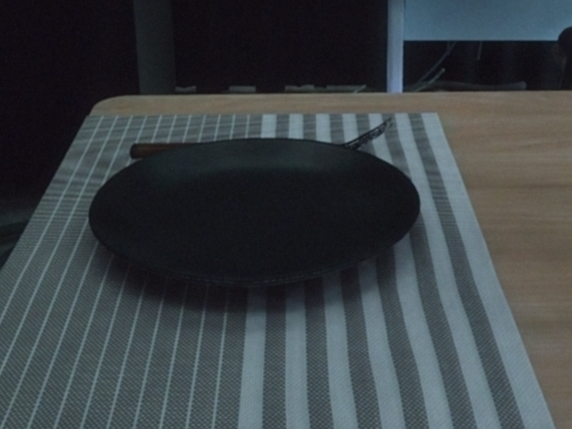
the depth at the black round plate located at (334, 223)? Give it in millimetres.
649
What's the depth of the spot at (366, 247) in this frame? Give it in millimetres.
602
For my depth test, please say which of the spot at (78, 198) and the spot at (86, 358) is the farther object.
spot at (78, 198)
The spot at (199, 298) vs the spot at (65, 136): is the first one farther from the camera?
No
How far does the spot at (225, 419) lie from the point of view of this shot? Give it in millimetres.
488
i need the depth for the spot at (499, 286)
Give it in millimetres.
597
